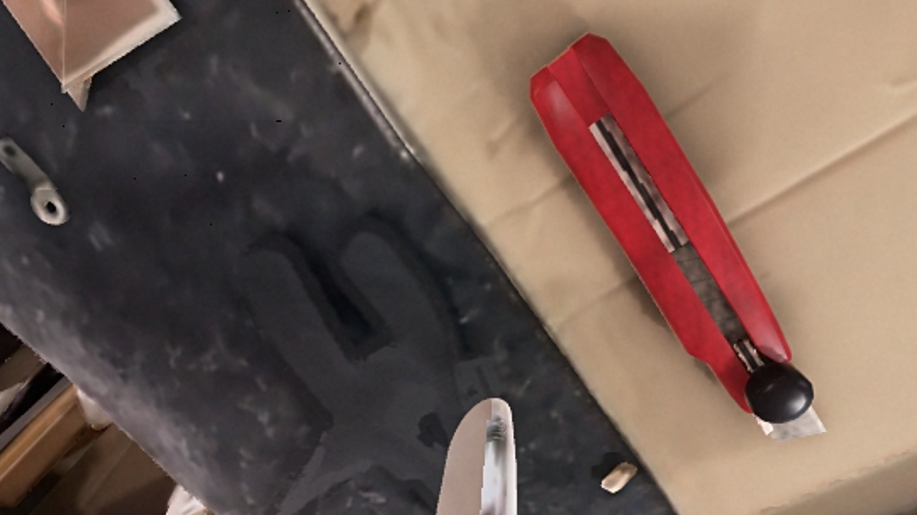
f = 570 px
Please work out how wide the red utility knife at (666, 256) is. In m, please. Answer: My estimate is 0.030 m.
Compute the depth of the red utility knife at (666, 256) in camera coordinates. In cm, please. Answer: 17.6 cm, roughly.
